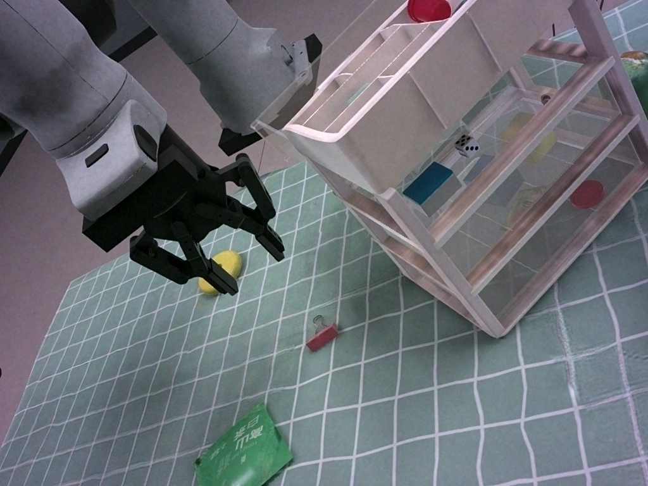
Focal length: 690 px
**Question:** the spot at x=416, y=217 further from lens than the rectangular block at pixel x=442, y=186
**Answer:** No.

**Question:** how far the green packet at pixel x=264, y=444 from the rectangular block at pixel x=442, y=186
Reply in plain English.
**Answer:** Taking depth into account, the green packet at pixel x=264, y=444 and the rectangular block at pixel x=442, y=186 are 30 cm apart.

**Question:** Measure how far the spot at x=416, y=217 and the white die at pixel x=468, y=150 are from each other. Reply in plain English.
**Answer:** Measured point to point, the spot at x=416, y=217 and the white die at pixel x=468, y=150 are 17 cm apart.

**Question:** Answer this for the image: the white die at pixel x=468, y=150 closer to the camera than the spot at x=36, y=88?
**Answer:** No.

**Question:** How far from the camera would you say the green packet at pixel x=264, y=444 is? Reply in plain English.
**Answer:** In this image, the depth of the green packet at pixel x=264, y=444 is roughly 66 cm.

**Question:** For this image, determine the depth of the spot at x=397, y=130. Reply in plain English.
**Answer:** Measured from the camera, the spot at x=397, y=130 is 47 cm away.

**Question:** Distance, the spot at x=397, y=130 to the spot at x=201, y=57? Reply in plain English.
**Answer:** The spot at x=201, y=57 lies at a distance from the spot at x=397, y=130 of about 63 cm.

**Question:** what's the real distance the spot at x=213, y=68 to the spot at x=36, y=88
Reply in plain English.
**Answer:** The straight-line distance between the spot at x=213, y=68 and the spot at x=36, y=88 is 58 cm.

